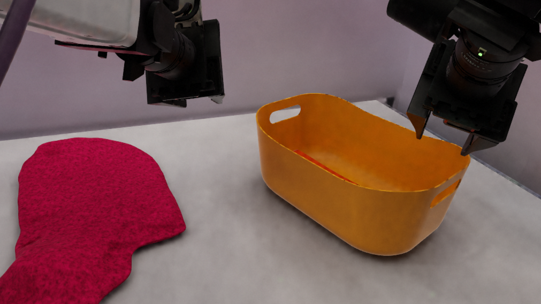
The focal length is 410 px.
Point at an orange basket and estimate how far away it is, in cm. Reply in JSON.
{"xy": [391, 167], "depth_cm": 70.6}
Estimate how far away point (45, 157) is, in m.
0.69
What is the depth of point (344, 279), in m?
0.53
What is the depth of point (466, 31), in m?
0.36
